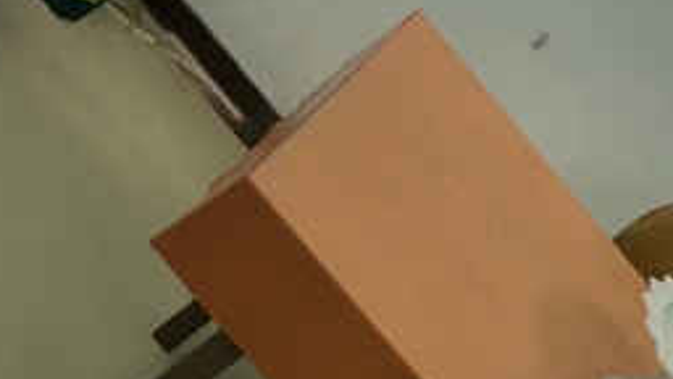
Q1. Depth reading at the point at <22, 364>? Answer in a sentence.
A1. I'd estimate 10 feet.

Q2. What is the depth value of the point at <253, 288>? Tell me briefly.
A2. Around 8 feet.

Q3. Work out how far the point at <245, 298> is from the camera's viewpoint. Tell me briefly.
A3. Approximately 8 feet.

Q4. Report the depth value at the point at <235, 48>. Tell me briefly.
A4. Depth: 13 feet.

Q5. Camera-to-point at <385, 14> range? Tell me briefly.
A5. About 13 feet.

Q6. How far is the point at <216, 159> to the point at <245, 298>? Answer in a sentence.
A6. I get 5 feet.

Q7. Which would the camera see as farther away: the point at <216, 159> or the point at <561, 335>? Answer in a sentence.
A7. That's the point at <216, 159>.

